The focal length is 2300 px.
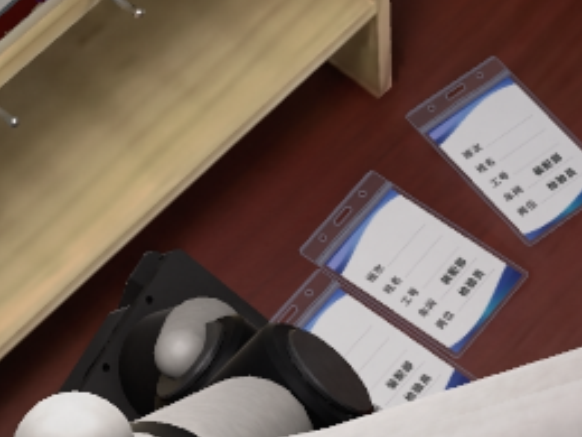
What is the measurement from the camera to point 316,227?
1365mm

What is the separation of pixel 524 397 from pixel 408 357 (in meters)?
0.741

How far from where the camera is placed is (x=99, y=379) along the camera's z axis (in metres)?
1.074

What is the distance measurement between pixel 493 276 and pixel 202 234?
0.174m

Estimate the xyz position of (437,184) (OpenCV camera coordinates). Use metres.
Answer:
(0.088, -0.020, 1.375)

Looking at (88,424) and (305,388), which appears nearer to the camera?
(88,424)

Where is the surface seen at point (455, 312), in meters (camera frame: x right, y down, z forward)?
(0.095, 0.054, 1.329)

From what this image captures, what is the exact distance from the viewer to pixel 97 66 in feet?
4.281

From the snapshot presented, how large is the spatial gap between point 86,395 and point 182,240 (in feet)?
2.333

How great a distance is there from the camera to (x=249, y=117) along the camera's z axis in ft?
4.216

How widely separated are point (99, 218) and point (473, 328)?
0.751 ft

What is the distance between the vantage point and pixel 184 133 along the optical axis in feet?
4.204

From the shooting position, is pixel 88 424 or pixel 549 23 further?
pixel 549 23

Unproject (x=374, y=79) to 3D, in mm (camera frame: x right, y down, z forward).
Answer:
(51, -84, 1390)

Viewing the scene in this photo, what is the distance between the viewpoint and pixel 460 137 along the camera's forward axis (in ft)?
4.556

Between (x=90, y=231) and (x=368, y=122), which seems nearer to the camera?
(x=90, y=231)

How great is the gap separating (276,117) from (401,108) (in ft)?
0.252

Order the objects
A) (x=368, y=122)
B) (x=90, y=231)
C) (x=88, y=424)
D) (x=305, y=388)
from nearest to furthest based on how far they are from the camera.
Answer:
1. (x=88, y=424)
2. (x=305, y=388)
3. (x=90, y=231)
4. (x=368, y=122)

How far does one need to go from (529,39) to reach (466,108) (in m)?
0.065

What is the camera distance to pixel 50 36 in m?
1.070

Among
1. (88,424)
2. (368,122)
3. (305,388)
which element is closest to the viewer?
(88,424)

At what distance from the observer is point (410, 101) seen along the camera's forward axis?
4.612ft

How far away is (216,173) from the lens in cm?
138.7
